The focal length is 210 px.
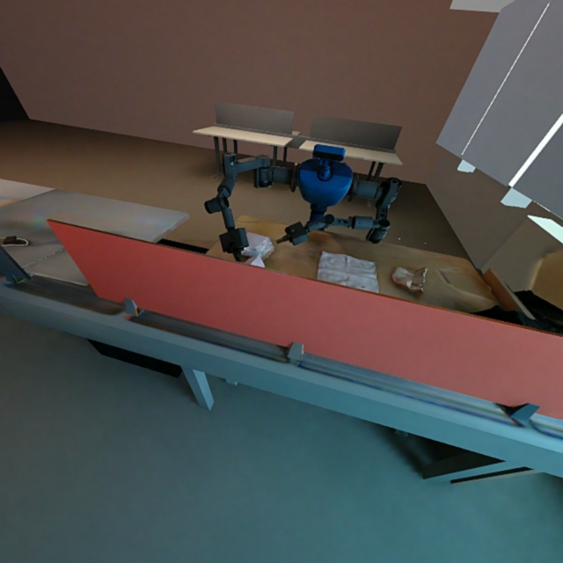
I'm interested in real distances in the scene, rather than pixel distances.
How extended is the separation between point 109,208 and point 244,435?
1.640m

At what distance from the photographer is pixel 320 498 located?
1036 mm

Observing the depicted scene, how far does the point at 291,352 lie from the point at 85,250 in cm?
68.7

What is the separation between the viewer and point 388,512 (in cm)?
102.1

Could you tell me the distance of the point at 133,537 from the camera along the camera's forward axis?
898 mm

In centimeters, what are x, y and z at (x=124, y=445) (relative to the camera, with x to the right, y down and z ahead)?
(-81.5, 85.2, 111.5)

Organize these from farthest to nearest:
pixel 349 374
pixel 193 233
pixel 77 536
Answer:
pixel 193 233 > pixel 77 536 > pixel 349 374

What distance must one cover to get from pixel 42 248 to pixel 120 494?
1223 millimetres

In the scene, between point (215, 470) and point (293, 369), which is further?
point (215, 470)

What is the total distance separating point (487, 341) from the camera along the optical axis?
491mm

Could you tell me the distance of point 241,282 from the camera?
559 mm

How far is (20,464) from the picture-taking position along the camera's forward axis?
3.379 feet

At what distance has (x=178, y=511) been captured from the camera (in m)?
0.964

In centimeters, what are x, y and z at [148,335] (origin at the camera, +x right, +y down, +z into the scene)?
(-46.5, 18.9, 74.9)

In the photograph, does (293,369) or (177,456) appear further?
(177,456)

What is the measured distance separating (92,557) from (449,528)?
1540 mm

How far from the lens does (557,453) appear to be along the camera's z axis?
0.619 m
